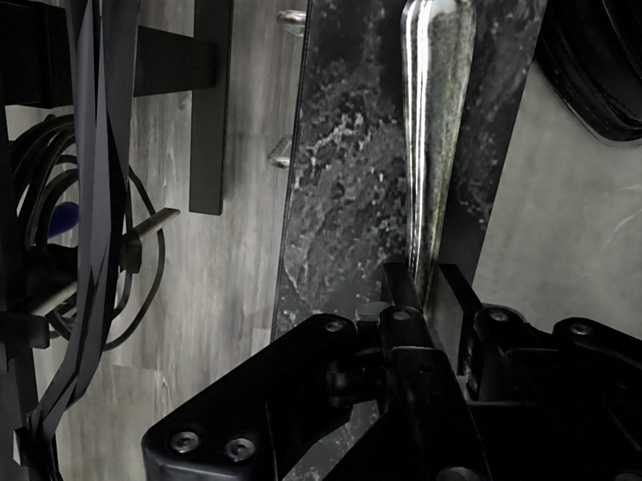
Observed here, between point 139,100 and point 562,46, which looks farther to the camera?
point 139,100

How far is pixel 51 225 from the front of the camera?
14.13 inches

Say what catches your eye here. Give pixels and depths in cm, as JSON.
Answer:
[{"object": "steel knife", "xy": [430, 91], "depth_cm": 14.2}]

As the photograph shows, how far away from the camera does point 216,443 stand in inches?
3.19

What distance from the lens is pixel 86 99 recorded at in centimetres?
8.5

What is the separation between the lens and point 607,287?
359 millimetres

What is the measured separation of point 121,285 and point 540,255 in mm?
1075

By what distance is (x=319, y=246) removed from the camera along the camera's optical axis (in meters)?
0.199

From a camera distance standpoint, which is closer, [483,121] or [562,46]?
[483,121]

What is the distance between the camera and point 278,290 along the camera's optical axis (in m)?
0.207

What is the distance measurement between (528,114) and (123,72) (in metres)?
0.298

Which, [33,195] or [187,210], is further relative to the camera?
[187,210]

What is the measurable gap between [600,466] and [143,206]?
1.146 meters

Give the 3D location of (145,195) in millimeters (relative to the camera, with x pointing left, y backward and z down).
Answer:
(166, -444, -43)

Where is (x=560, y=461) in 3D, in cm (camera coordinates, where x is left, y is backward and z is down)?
(-4.1, -8.1, 3.8)

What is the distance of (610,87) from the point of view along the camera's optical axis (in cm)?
28.4

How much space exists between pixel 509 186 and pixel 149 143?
91.3 cm

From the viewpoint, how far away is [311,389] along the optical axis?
0.129 meters
